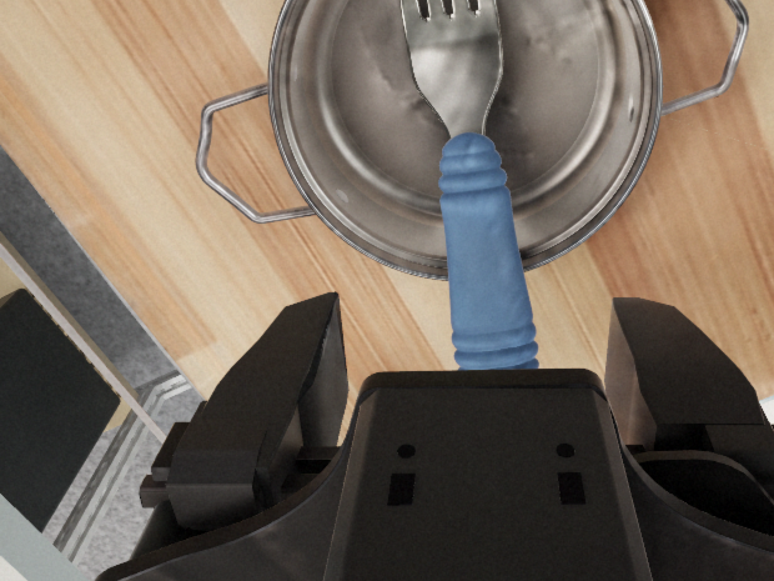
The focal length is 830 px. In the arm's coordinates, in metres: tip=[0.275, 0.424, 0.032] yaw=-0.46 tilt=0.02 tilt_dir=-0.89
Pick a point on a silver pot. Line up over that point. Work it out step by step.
Silver pot: at (576, 28)
Where the gripper would land: (473, 233)
Error right in the picture ≈ 0.028 m
Error up in the picture ≈ 0.044 m
Picture right, in the arm's axes = (cos(yaw), sin(yaw)) = (cos(-0.46), sin(-0.46)) = (0.896, -0.444)
Picture up, in the arm's axes = (-sin(yaw), cos(yaw)) = (0.444, 0.896)
Move = error right × picture right + error up × picture up = 0.028 × (0.896, -0.444) + 0.044 × (0.444, 0.896) = (0.045, 0.027) m
Target = tip + move = (0.275, 0.424) + (0.045, 0.027) = (0.320, 0.451) m
Distance to move = √(0.045² + 0.027²) = 0.052 m
Lined up before the move (within 0.02 m)? 0.052 ≥ 0.02, so no
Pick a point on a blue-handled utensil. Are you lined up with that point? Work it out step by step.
Blue-handled utensil: at (493, 261)
Where the gripper would land: (473, 233)
Error right in the picture ≈ 0.004 m
Error up in the picture ≈ -0.007 m
Picture right, in the arm's axes = (cos(yaw), sin(yaw)) = (cos(-0.46), sin(-0.46)) = (0.896, -0.444)
Picture up, in the arm's axes = (-sin(yaw), cos(yaw)) = (0.444, 0.896)
Move = error right × picture right + error up × picture up = 0.004 × (0.896, -0.444) + (-0.007) × (0.444, 0.896) = (0.000, -0.008) m
Target = tip + move = (0.275, 0.424) + (0.000, -0.008) = (0.275, 0.416) m
Distance to move = √(0.000² + (-0.008)²) = 0.008 m
Lined up (within 0.02 m)? 0.008 < 0.02, so yes
